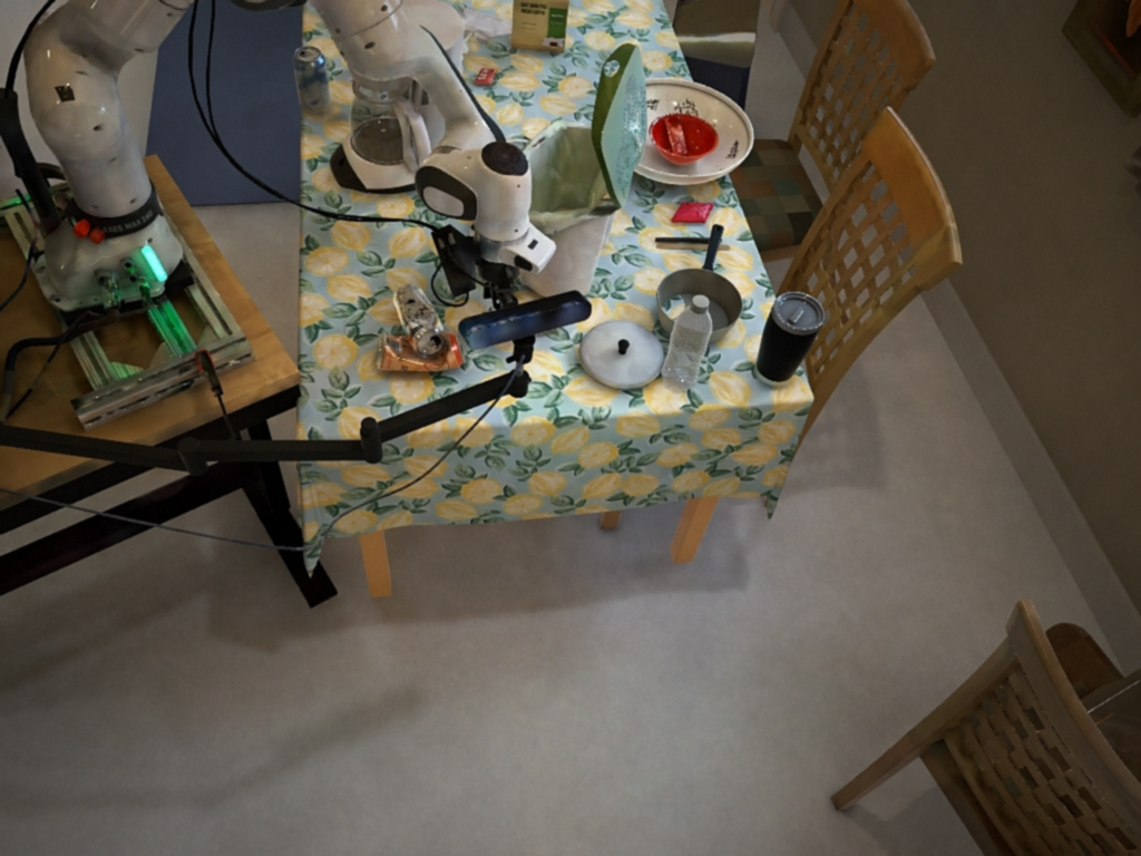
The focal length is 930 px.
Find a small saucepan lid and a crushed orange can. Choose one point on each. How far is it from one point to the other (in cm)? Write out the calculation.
Small saucepan lid: at (601, 357), depth ~ 164.8 cm
Crushed orange can: at (392, 357), depth ~ 157.1 cm
Offset in the image plane ~ 35.4 cm
Depth offset = 164.8 - 157.1 = 7.7 cm
Distance = sqrt(offset in the image plane**2 + depth offset**2) = sqrt(35.4**2 + 7.7**2) = 36.2 cm
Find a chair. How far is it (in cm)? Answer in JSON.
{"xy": [782, 204], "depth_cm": 245.2}
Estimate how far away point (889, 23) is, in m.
2.174
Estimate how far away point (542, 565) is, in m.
2.267
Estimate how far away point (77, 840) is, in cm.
182.6
